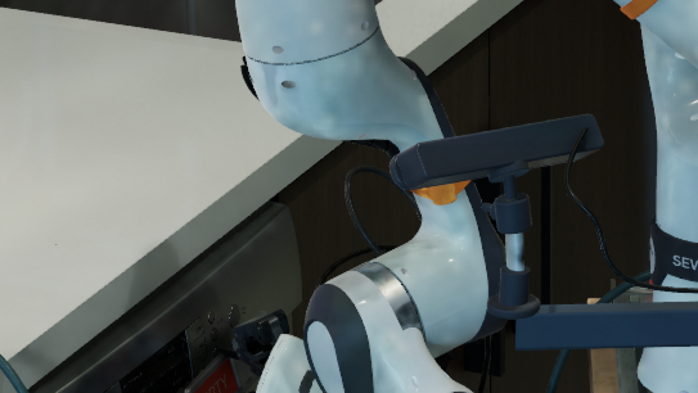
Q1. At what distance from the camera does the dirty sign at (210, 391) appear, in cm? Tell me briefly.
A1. Close to 382 cm.

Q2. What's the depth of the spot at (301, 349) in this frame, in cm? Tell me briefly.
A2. 365 cm from the camera.

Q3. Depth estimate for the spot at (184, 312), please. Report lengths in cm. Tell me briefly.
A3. Looks like 382 cm.

